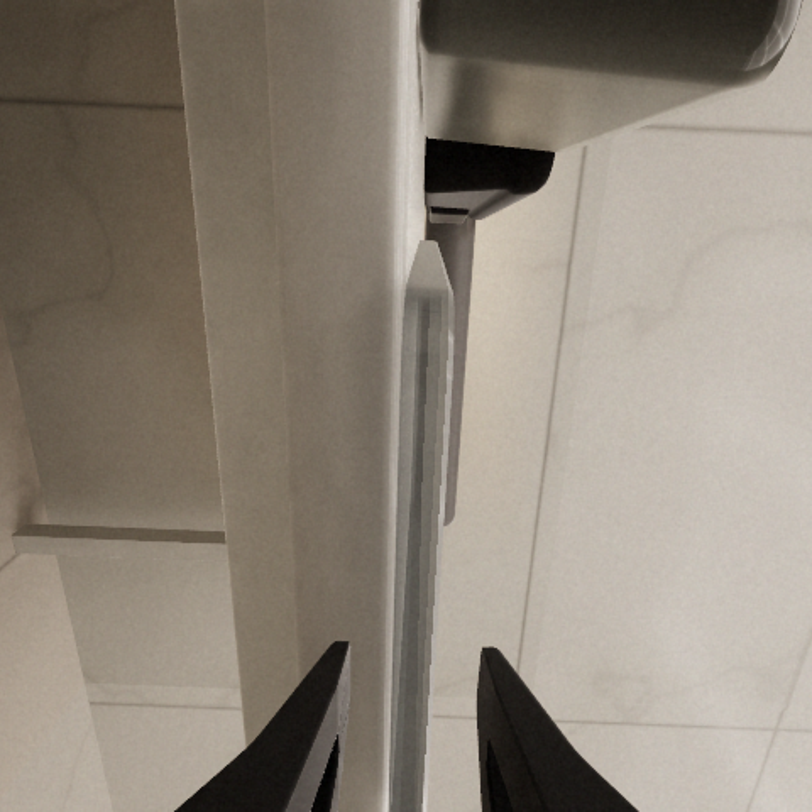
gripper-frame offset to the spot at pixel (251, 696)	left 69 millimetres, down 108 millimetres, forward 93 millimetres
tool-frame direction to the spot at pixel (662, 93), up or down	up
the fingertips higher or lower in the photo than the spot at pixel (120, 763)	higher
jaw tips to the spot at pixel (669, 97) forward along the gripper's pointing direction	70 millimetres
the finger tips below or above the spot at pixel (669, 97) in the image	below
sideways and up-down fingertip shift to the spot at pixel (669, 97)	right 61 millimetres, up 107 millimetres
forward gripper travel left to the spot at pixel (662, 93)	68 millimetres
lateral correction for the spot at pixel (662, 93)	right
